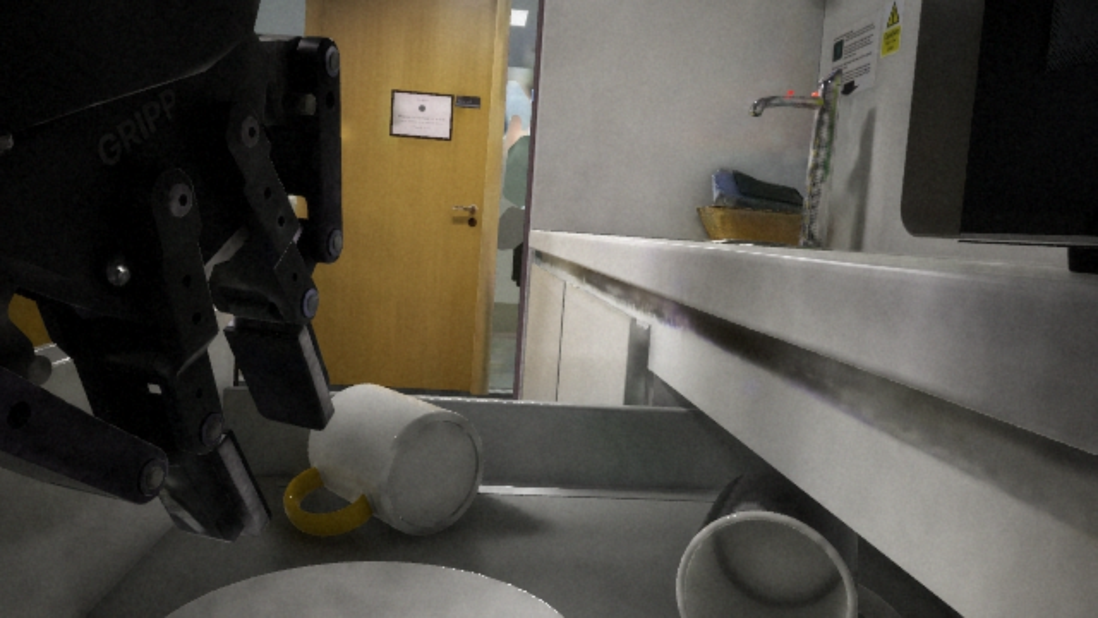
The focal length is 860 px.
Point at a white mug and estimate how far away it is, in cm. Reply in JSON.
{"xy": [393, 445], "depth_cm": 52.9}
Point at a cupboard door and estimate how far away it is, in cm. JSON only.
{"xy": [603, 373], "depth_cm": 82.1}
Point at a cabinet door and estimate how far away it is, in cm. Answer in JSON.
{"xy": [542, 297], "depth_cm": 144.5}
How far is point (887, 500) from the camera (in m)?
0.311
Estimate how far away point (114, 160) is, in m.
0.157
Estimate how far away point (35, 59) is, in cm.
12.6
